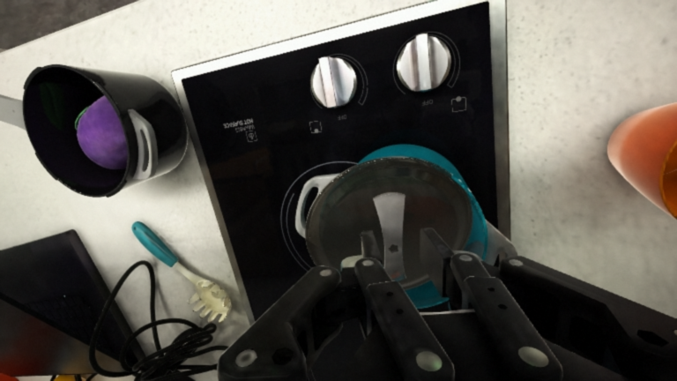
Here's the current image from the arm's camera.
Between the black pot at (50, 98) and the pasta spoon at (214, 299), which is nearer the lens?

the black pot

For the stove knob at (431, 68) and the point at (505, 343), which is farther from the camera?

the stove knob at (431, 68)

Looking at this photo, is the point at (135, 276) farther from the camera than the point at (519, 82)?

yes

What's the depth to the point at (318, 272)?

~12.1 cm

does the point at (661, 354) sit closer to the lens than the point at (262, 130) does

yes

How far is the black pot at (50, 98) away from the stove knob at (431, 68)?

~34.2 cm

